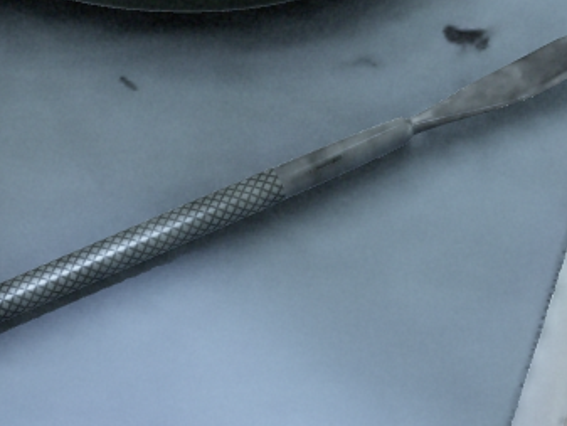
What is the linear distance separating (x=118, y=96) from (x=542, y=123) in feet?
0.189

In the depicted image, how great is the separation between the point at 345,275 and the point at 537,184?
28 mm

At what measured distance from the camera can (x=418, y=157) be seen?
67.9cm

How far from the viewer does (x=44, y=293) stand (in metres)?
0.671

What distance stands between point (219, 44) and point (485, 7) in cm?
3.6

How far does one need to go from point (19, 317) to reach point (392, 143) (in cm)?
5.4

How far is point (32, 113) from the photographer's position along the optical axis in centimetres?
69.1

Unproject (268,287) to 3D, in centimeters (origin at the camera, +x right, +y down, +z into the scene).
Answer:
(-0.2, 1.0, 67.1)

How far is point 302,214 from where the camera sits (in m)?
0.677

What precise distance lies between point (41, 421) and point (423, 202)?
5.8cm

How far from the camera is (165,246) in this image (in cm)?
67.3

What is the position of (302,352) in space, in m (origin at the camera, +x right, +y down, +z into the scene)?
(0.002, 0.018, 0.665)

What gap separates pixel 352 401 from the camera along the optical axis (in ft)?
2.165

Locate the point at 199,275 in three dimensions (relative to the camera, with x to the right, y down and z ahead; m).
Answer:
(-0.011, 0.008, 0.674)

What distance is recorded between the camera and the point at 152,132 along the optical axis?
0.687 metres

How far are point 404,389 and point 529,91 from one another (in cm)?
4.6

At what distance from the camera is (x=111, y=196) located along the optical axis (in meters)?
0.682

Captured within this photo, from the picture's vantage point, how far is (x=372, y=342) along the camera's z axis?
2.180 ft
